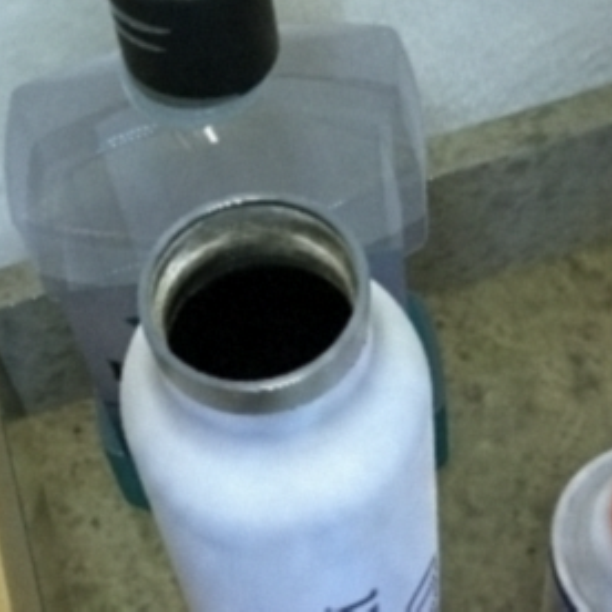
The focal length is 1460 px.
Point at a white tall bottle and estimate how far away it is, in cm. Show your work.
Position in the image: (313, 433)
Opposite edges: (120, 402), (431, 402)
Size in the image = 431 − 120 = 311 px
Physical size ≈ 7.1 cm
Distance = focal length × physical size / size in the image = 1460 × 7.1 / 311 = 33.3 cm
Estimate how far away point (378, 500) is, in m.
0.325
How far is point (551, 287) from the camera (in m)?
0.585
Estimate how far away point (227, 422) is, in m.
0.312
